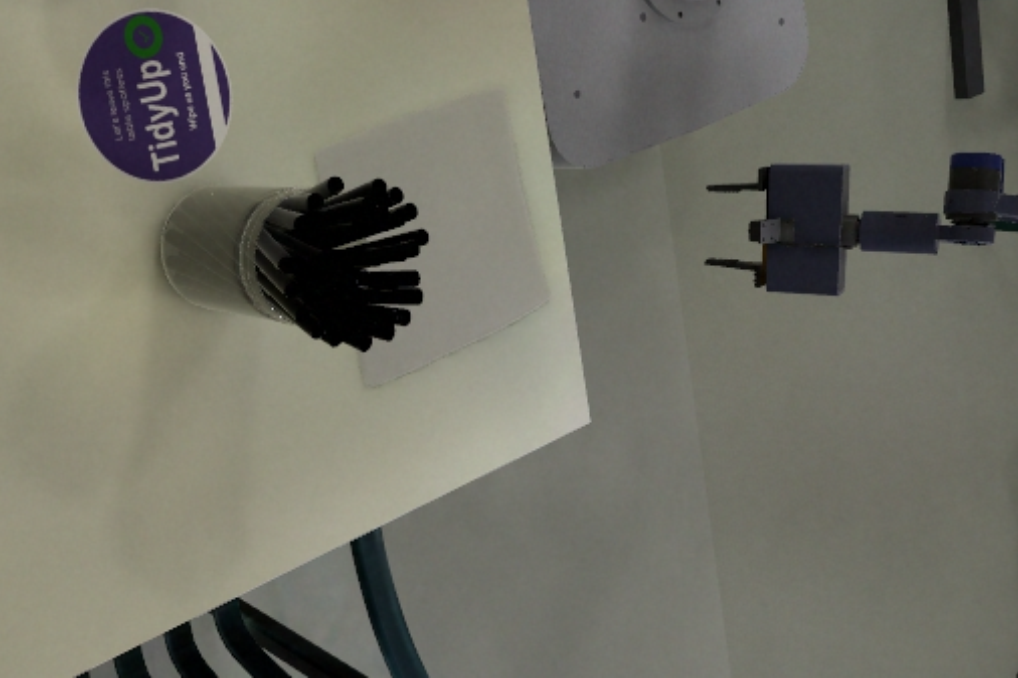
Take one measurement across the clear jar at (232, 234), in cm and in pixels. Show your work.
True size ≈ 9.0 cm
Edge pixels: (225, 311), (238, 185)
Size in the image = √((238 - 225)² + (311 - 185)²) = 127 px
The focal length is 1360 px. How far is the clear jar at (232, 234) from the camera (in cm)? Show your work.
Depth = focal length × true size / size in the image = 1360 × 9.0 / 127 = 96.4 cm
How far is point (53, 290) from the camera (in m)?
0.948
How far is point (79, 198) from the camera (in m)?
0.954
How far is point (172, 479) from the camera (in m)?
1.022
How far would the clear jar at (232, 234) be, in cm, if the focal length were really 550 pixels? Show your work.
Depth = focal length × true size / size in the image = 550 × 9.0 / 127 = 39.0 cm
